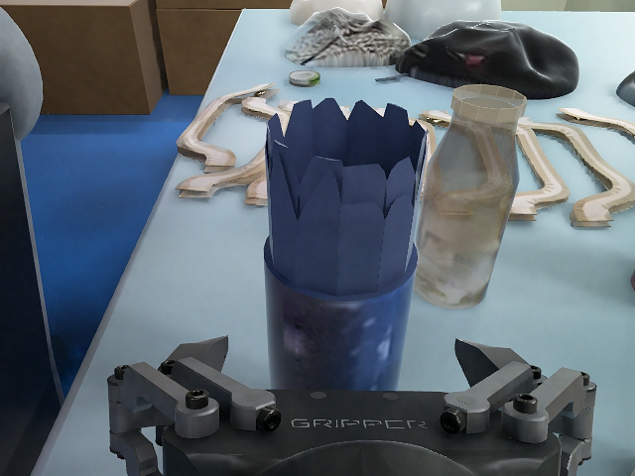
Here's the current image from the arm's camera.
**Question:** Could you estimate how far the black cloth at x=534, y=70 is from the camera?
**Answer:** approx. 774 mm

**Question:** Would you say the blue cylinder at x=319, y=220 lies more than 80 mm from where the camera is? Yes or no?
**Answer:** yes

**Question:** How far off is the black cloth at x=534, y=70 from the translucent bottle at x=470, y=221?
**Answer:** approx. 561 mm

**Question:** The translucent bottle at x=470, y=221 — depth?
**Answer:** approx. 335 mm

**Question:** In terms of depth, which comes first from the camera: the point at x=229, y=138 or the point at x=158, y=424?
**Answer:** the point at x=158, y=424

**Question:** What's the distance to the point at x=248, y=377 from the camera position?
**Answer:** approx. 328 mm

**Question:** distance from camera to the point at x=239, y=192?
**Answer:** approx. 525 mm

